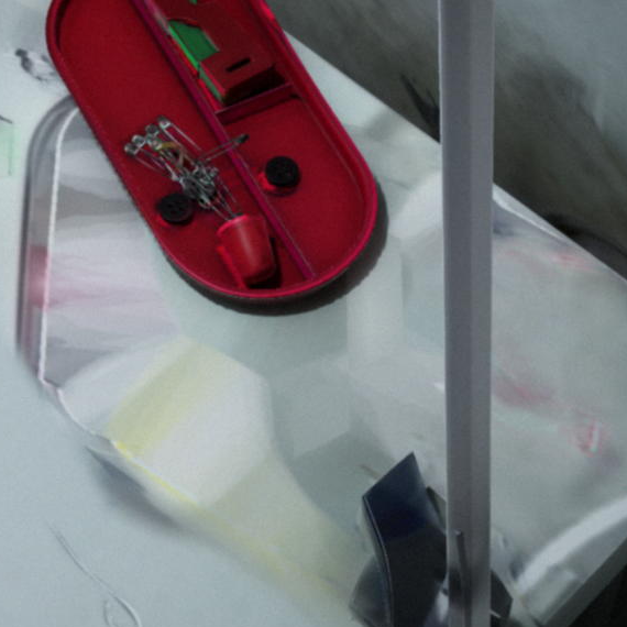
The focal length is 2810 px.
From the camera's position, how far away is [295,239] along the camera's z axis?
889mm

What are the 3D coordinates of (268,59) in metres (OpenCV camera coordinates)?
(-0.014, -0.082, 0.912)

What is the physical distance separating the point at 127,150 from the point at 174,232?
0.035 meters

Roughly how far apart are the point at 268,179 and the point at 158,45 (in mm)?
65

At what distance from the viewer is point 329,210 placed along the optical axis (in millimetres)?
895

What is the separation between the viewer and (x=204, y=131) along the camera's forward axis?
0.909 meters

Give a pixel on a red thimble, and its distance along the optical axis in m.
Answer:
(250, 266), 0.870 m

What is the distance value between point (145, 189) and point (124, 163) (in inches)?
0.48

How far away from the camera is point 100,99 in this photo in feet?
3.000

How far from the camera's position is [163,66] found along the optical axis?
36.32 inches

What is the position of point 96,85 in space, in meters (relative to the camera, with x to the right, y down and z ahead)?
(-0.071, -0.075, 0.917)

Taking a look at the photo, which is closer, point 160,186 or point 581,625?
point 160,186

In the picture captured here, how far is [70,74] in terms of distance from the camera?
3.016 feet

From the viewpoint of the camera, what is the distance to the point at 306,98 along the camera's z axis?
36.09 inches

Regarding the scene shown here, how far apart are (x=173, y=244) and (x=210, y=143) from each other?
0.134ft

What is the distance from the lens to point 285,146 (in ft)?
2.978

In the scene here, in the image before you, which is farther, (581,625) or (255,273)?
(581,625)
